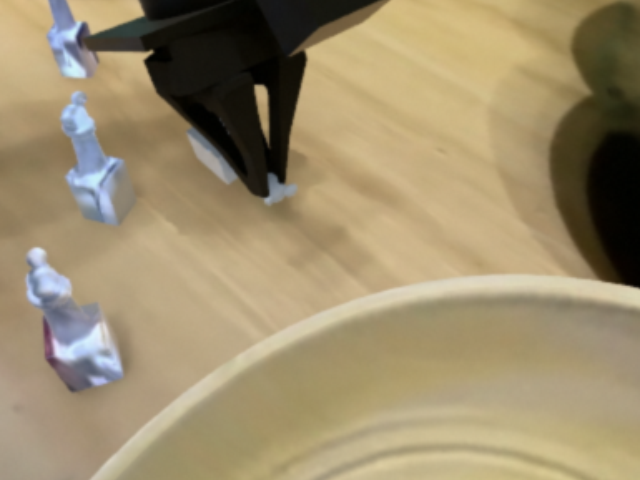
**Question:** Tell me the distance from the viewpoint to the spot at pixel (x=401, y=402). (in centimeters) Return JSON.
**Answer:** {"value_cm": 17.5}

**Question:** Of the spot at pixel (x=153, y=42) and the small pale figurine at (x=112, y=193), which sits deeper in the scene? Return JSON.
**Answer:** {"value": "small pale figurine at (x=112, y=193)"}

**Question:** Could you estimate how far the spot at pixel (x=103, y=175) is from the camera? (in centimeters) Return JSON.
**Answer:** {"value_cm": 29.3}

